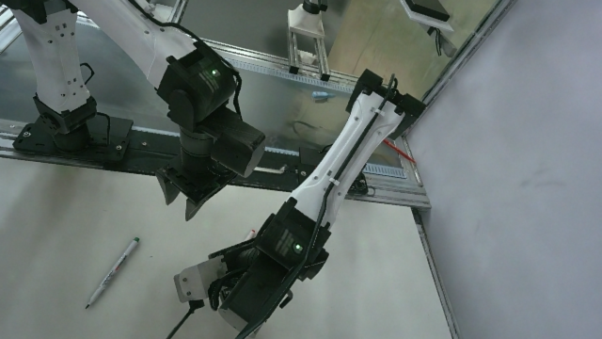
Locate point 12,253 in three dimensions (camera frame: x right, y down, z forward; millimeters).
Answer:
(-495, 144, 513)

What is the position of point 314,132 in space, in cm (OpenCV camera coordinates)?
(4.2, -11.5, 92.9)

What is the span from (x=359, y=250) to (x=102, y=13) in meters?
0.652

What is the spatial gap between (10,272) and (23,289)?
3.8cm

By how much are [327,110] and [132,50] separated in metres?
0.726

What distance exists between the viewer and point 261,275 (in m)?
0.366

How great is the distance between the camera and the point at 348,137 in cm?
37.1

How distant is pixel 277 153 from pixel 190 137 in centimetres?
42.0

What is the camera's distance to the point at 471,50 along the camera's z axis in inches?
31.85

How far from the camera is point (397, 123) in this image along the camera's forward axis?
1.239 feet

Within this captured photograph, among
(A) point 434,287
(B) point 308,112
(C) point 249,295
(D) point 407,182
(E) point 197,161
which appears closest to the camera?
(C) point 249,295

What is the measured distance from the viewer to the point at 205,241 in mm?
626

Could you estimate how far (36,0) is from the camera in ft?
1.197

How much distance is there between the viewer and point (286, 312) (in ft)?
1.938

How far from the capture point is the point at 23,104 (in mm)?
684

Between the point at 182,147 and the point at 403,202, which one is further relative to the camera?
the point at 403,202

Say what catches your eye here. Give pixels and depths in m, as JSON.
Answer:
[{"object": "white pen", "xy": [92, 299], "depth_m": 0.502}]

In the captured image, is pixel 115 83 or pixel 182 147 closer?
pixel 182 147
